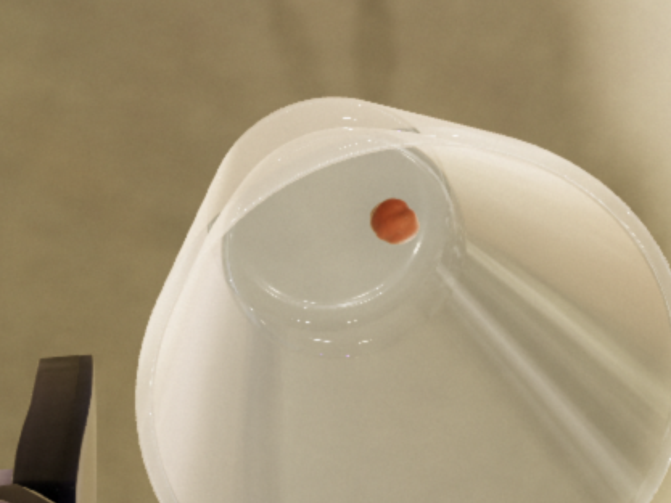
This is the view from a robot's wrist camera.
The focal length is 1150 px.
Input: Can you tell if point (346, 12) is more than 17 cm away from the camera?
Output: Yes.
Input: Can you tell how far the clear cup at (343, 368) is from the camera? I need it in centimetres. Just the number.
Output: 22.3
Input: Point (26, 122) — depth? I need it in centimetres. Just the number.
Output: 22.1
Input: Is point (45, 13) more in the foreground than point (110, 458)?
Output: Yes.
Input: Taking 46 cm as the threshold, is point (137, 330) beyond it from the camera?
Output: No.
Input: What distance is point (573, 36) from the camera at? I need it in centimetres. Just the number.
Output: 23.2
